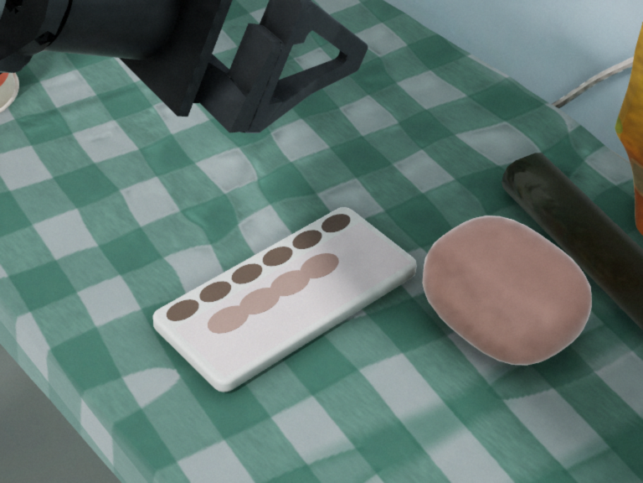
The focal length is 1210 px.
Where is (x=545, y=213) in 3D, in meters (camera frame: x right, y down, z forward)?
(0.146, -0.018, 0.792)

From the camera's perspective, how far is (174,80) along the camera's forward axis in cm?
53.1

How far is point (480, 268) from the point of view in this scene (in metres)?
0.701

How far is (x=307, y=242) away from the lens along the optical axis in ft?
2.533

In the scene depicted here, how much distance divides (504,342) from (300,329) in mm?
119

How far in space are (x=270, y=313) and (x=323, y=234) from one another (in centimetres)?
7.7

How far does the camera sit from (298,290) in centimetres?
74.1

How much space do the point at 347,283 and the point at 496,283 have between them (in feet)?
0.329

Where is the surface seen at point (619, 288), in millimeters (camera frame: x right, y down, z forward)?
(183, 28, 744)

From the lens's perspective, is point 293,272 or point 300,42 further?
point 293,272

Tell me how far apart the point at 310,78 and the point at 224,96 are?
51 mm

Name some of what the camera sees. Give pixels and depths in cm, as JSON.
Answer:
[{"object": "white cable", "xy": [624, 64], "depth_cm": 83.2}, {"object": "white rectangular block", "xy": [335, 274], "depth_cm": 75.2}]

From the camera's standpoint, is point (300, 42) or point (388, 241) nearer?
point (300, 42)

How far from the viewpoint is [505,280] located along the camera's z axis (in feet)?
2.276

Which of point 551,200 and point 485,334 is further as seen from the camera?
point 551,200

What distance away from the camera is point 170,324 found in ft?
2.354

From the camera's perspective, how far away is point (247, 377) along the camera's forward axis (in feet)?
2.291

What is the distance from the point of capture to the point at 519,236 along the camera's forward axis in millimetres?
720
